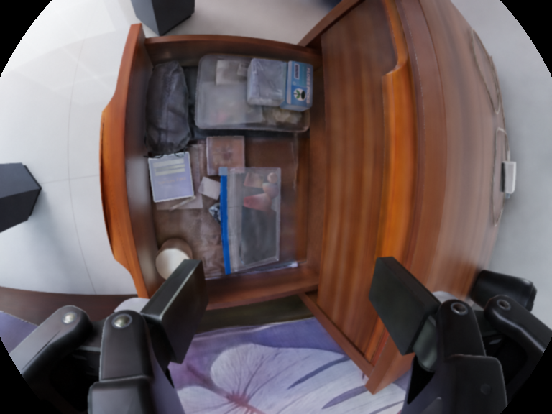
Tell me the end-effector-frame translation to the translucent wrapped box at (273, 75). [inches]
I'd say 0.4 inches left, 7.4 inches up and 9.6 inches forward.
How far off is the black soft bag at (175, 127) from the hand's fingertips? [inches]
The gap is 11.9 inches.
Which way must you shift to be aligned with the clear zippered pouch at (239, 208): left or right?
Hmm, left.
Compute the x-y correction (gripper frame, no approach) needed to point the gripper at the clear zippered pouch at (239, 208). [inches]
To line the gripper up with the clear zippered pouch at (239, 208) in its own frame, it should move 2.7 inches left and 1.4 inches down.
